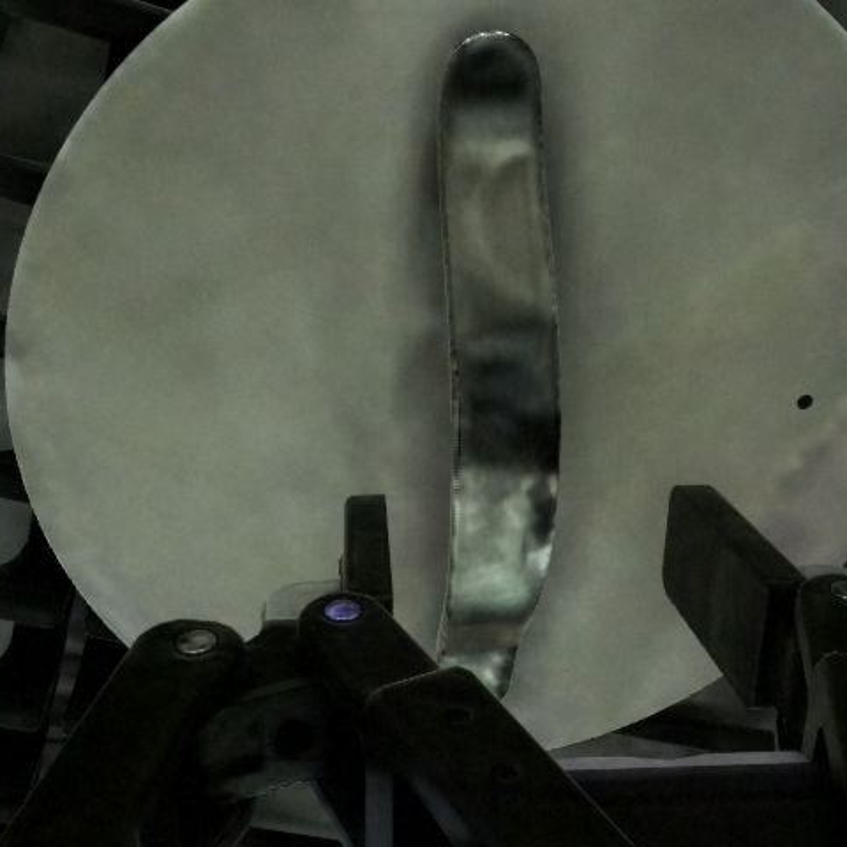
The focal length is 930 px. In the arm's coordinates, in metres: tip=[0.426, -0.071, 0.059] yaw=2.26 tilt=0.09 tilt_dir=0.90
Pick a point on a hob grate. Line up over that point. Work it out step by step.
Hob grate: at (11, 697)
Where the gripper would land: (516, 512)
Gap right in the image: about -0.122 m
Gap up in the image: about -0.079 m
Image right, in the arm's axes = (cos(yaw), sin(yaw)) = (cos(2.26), sin(2.26)) = (-0.636, 0.772)
Image up, in the arm's axes = (-sin(yaw), cos(yaw)) = (-0.772, -0.636)
Move = gap right * image right + gap up * image up = -0.122 * (-0.636, 0.772) + (-0.079) * (-0.772, -0.636) = (0.139, -0.044) m
New position = tip + move = (0.426, -0.071) + (0.139, -0.044) = (0.565, -0.115) m
Distance to move = sqrt(0.139^2 + (-0.044)^2) = 0.146 m
Lined up already (within 0.02 m)? 0.146 >= 0.02, so no
